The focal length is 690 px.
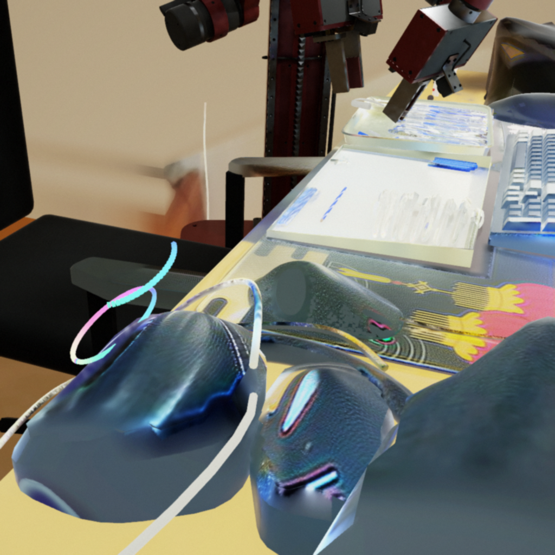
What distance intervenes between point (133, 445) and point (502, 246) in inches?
18.87

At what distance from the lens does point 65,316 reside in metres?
1.104

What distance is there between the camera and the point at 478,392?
32.0 centimetres

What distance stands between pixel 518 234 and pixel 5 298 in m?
0.831

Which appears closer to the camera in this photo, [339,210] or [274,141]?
[339,210]

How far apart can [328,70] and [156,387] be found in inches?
48.27

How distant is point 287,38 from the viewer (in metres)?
1.483

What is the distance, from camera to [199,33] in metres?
1.087

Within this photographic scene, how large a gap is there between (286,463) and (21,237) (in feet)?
3.687

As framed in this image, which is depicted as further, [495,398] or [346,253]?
[346,253]

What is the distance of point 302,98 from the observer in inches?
60.95

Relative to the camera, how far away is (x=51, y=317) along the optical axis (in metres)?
1.098

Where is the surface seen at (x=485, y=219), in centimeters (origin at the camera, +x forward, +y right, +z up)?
(77.3, 23.4, 6.5)

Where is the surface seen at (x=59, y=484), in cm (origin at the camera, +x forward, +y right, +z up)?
(37.0, -11.7, -11.1)

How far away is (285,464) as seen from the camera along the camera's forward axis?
36.3cm

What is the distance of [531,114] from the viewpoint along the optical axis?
1.136m

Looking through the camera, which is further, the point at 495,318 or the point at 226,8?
the point at 226,8
